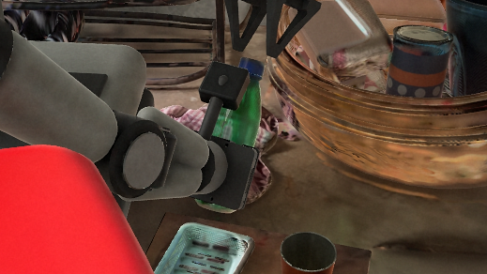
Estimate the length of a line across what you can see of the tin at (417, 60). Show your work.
Real size ≈ 8.5 cm
Opposite edges: (391, 57), (447, 65)
Size in the image = √((447 − 391)² + (65 − 57)²) = 57 px
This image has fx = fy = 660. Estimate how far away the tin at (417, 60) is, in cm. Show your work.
Depth = focal length × real size ÷ size in the image = 660 × 8.5 ÷ 57 = 98.4 cm
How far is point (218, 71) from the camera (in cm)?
67.9
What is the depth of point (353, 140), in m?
1.02
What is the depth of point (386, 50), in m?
1.03
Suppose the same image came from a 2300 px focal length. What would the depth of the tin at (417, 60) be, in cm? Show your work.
Depth = focal length × real size ÷ size in the image = 2300 × 8.5 ÷ 57 = 343.0 cm
